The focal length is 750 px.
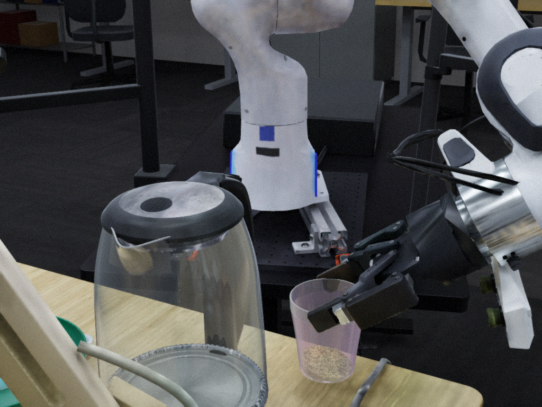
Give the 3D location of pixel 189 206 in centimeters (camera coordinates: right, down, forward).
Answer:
(-6.7, 0.3, 61.9)

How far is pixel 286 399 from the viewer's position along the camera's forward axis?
2.505 ft

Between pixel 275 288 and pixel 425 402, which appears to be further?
pixel 275 288

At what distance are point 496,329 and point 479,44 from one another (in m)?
1.824

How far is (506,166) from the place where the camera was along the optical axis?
2.146ft

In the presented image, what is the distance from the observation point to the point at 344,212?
139.5cm

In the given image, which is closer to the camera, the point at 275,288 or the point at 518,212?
the point at 518,212

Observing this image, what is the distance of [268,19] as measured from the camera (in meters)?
1.150

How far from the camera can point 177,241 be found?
1.950 ft

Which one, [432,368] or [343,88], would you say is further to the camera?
[432,368]

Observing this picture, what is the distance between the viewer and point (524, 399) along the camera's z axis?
207.9cm

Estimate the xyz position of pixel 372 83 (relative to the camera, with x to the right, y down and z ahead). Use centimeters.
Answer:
(27.9, -32.9, 207.7)

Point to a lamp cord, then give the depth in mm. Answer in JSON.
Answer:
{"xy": [363, 390], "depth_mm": 741}

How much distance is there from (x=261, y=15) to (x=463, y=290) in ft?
1.695

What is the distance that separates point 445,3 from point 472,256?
28.0 cm

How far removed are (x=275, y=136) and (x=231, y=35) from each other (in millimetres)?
174

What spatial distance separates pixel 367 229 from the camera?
135.2cm

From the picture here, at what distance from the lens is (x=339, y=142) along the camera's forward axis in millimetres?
1742
